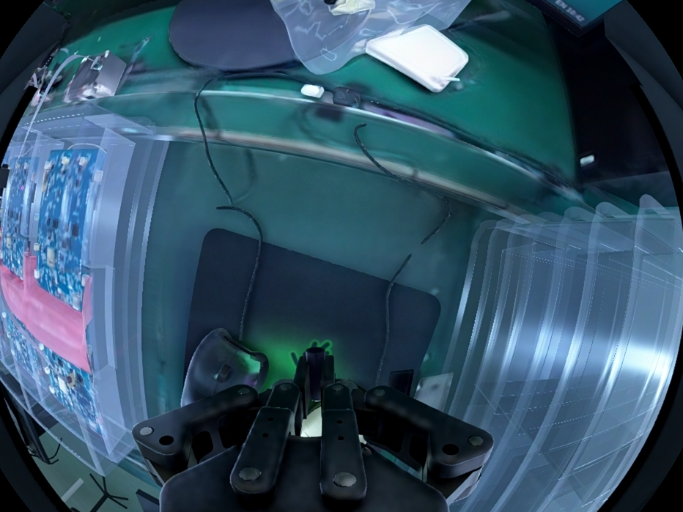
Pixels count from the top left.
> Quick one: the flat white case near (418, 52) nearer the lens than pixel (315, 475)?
nope
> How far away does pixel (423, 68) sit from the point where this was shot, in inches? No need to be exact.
approximately 7 in
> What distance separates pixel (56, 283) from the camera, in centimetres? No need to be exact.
approximately 16 cm
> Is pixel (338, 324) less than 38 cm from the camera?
yep
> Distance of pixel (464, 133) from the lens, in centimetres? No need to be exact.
approximately 20 cm
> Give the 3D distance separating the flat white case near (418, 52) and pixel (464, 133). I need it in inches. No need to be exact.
approximately 3 in
